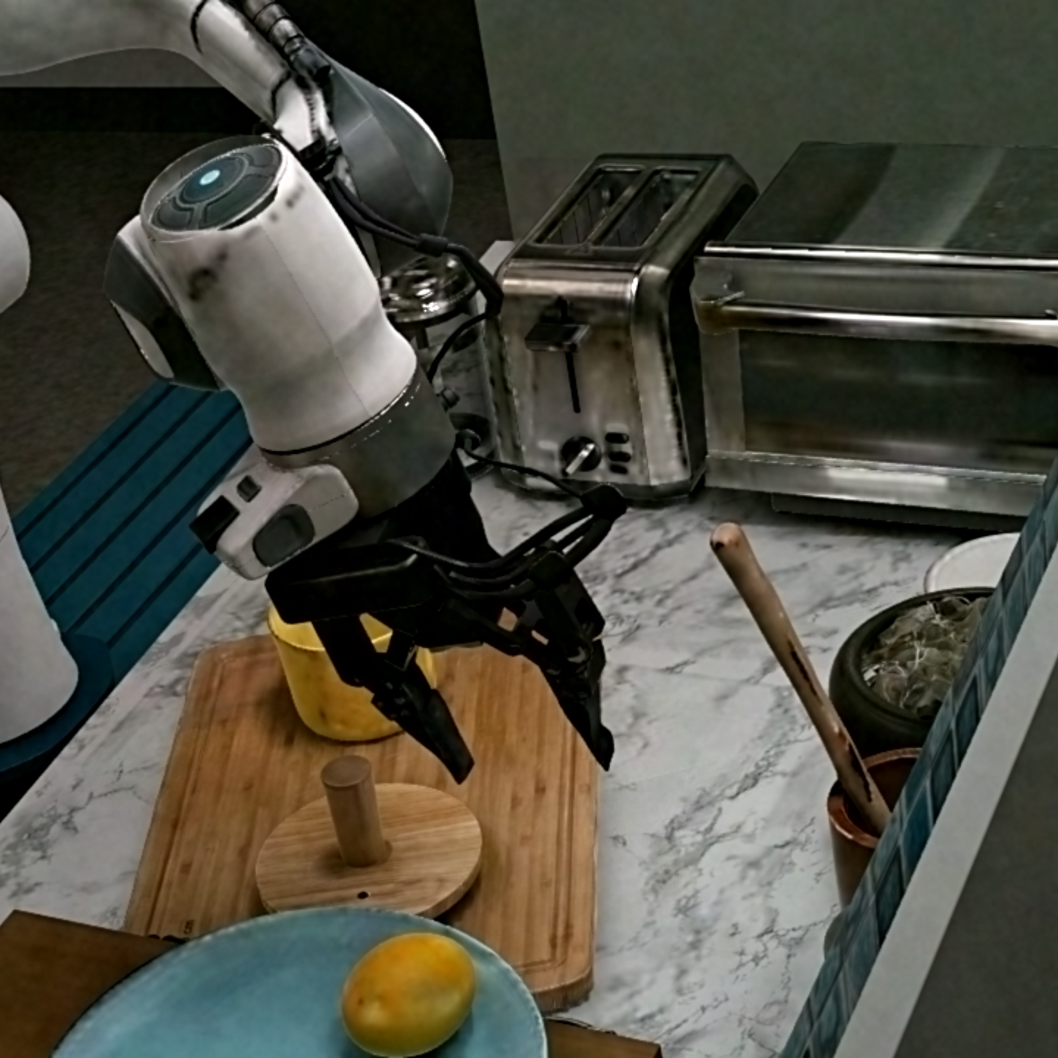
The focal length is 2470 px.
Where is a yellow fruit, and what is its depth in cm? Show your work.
Location: (398, 997)
Endpoints: (342, 995), (474, 995)
Span in pixels = 474 - 342 = 132 px
Actual span ≈ 6.6 cm
Distance = focal length · actual span / span in pixels = 2470 · 6.6 / 132 = 123.5 cm
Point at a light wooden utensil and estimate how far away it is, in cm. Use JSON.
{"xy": [860, 781], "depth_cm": 132.6}
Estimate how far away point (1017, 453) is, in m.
1.732
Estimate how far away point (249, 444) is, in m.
2.289
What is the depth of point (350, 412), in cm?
116.0
